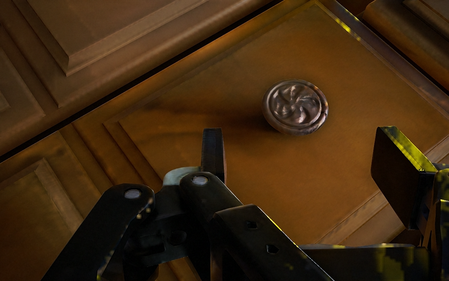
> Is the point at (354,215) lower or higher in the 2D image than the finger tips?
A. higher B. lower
B. lower
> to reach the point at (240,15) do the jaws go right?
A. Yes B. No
B. No
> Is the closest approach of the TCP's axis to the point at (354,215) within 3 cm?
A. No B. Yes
A. No
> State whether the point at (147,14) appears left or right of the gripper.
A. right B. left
B. left
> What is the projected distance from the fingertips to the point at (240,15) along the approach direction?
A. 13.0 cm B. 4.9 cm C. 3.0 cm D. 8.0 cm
A. 13.0 cm
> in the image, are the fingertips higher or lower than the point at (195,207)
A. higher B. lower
A. higher
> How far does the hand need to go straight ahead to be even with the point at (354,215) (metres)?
0.012 m
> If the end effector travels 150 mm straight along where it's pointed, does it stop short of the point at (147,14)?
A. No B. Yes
A. No
